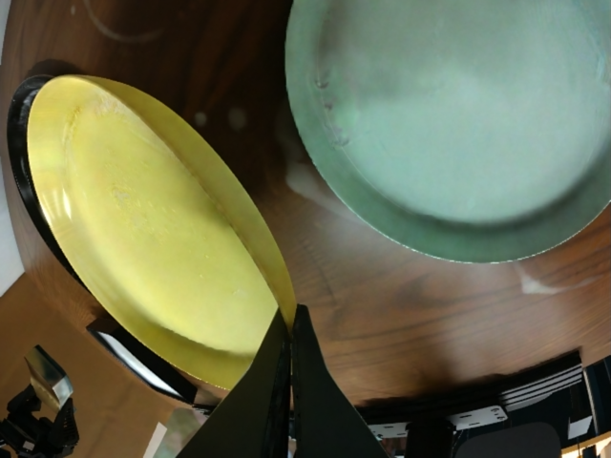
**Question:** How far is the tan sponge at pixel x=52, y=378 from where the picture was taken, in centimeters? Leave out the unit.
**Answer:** 21.3

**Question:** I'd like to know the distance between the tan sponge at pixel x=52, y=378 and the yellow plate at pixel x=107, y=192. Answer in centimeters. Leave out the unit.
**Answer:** 30.7

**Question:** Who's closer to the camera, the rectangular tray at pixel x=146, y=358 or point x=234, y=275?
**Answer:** point x=234, y=275

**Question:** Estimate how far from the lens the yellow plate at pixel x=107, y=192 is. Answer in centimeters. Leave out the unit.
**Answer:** 11.6

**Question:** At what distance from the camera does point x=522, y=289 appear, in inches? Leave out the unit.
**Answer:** 6.8

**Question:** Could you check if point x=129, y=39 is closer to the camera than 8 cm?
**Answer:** Nope

